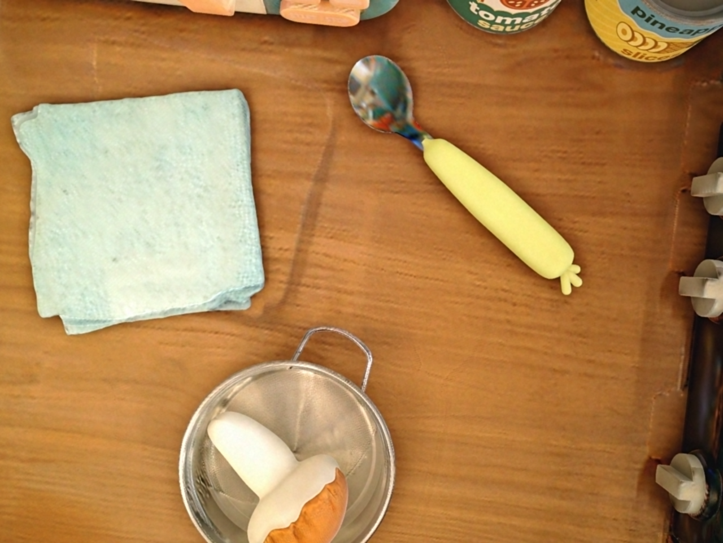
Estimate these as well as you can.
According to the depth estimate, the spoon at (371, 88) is 34.9 centimetres from the camera.
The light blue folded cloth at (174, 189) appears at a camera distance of 35.2 centimetres.
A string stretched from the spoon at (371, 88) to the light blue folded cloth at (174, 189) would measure 10.8 centimetres.
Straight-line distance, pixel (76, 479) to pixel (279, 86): 22.2 centimetres.
